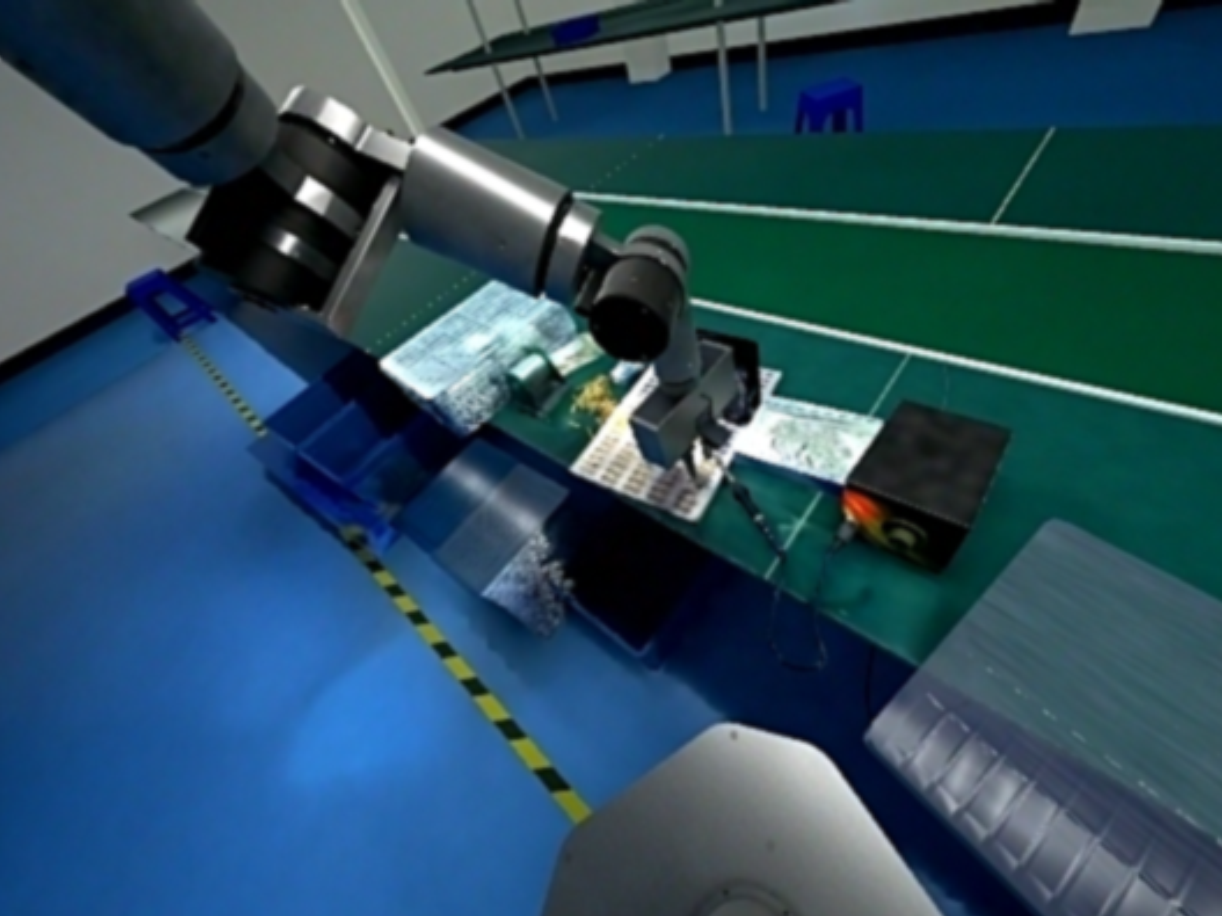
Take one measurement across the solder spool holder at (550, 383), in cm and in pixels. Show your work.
Actual span ≈ 11.9 cm
Edge pixels: (510, 398), (569, 389)
Span in pixels = √((569 − 510)² + (398 − 389)²) = 60 px
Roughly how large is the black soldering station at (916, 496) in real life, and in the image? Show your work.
Actual span ≈ 18.5 cm
Edge pixels: (900, 558), (941, 410)
Span in pixels = √((941 − 900)² + (558 − 410)²) = 154 px
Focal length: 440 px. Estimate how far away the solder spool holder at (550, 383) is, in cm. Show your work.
Depth = focal length × actual span / span in pixels = 440 × 11.9 / 60 = 87.3 cm
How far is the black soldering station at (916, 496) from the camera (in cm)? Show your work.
Depth = focal length × actual span / span in pixels = 440 × 18.5 / 154 = 52.9 cm
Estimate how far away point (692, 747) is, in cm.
82.5
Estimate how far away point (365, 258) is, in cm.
32.4
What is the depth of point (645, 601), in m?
1.41
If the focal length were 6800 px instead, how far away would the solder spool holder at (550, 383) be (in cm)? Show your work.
Depth = focal length × actual span / span in pixels = 6800 × 11.9 / 60 = 1348.7 cm
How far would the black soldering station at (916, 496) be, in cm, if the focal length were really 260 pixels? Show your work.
Depth = focal length × actual span / span in pixels = 260 × 18.5 / 154 = 31.2 cm
